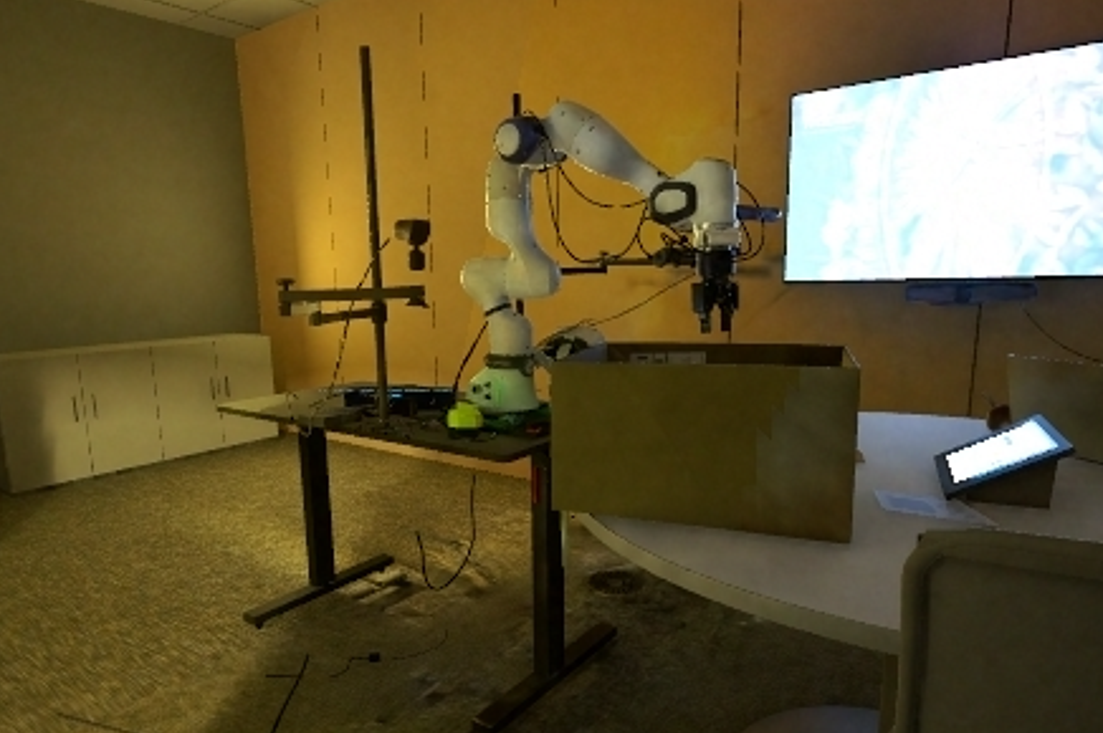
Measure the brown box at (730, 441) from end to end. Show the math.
Real size ≈ 46.1 cm
Opposite edges: (552, 438), (857, 444)
Size in the image = sqrt((857 - 552)^2 + (444 - 438)^2) = 305 px
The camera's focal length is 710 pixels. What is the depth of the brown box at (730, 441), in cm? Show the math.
Depth = focal length * real size / size in the image = 710 * 46.1 / 305 = 107.3 cm
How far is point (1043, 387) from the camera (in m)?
1.513
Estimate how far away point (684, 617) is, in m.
2.335
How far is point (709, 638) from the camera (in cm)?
220.4
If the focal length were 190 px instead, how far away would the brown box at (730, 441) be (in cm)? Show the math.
Depth = focal length * real size / size in the image = 190 * 46.1 / 305 = 28.7 cm
